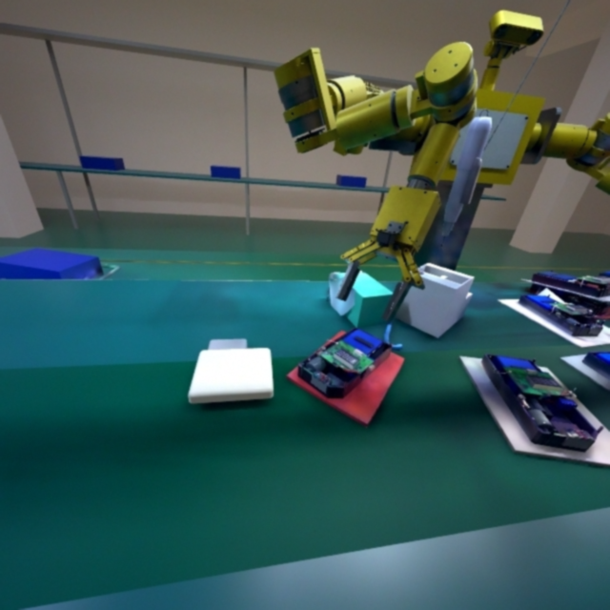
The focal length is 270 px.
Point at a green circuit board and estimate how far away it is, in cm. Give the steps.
Location: (351, 357)
Endpoints: (329, 347), (365, 369)
Span in pixels = √((365 − 329)² + (369 − 347)²) = 42 px
Real span ≈ 8.2 cm
Distance from the camera = focal length × real span ÷ span in pixels = 270 × 8.2 ÷ 42 = 52.7 cm
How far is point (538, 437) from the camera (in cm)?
43.1
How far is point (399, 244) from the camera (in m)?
0.466
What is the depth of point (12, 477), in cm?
34.5
